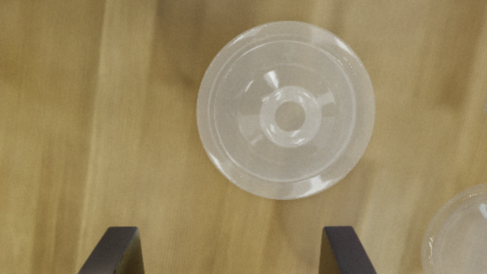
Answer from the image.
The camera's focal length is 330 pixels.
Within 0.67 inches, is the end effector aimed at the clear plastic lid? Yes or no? No
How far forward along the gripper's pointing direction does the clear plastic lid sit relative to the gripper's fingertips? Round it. 3 inches
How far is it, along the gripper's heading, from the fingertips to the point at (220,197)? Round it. 4 inches
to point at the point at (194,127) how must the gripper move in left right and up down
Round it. Left: 1 inch, up: 0 inches
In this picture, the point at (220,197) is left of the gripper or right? Left
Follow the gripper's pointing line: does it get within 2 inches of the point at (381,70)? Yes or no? No
